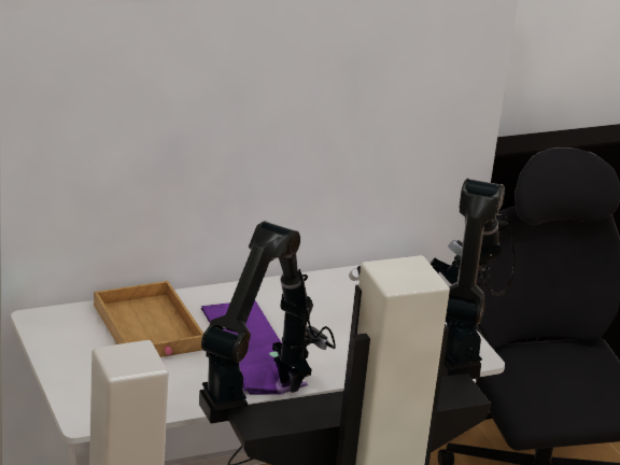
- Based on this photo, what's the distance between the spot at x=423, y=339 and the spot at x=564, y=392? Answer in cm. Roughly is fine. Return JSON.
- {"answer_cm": 136}
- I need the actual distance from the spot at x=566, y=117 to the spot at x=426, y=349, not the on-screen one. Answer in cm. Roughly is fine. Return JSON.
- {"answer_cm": 172}
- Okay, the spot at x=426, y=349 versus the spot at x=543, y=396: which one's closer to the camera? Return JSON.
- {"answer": "spot at x=426, y=349"}
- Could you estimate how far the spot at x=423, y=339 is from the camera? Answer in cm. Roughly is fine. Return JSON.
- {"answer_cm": 358}
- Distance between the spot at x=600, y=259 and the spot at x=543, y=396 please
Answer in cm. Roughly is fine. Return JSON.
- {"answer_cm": 48}
